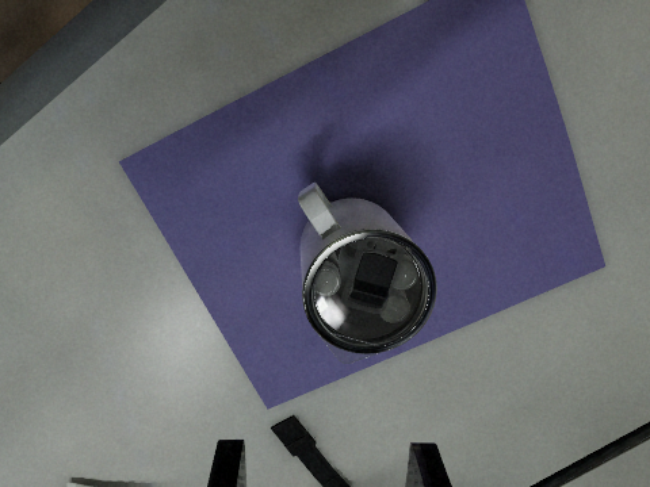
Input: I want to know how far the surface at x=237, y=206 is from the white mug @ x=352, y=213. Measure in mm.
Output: 103 millimeters.
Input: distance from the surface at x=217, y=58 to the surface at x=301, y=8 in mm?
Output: 72 millimeters.
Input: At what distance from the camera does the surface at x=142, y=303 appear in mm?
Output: 385 millimeters.
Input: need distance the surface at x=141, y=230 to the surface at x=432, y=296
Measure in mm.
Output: 240 millimeters.
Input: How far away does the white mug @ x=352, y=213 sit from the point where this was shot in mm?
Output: 316 millimeters.
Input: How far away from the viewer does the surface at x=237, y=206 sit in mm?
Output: 364 millimeters.
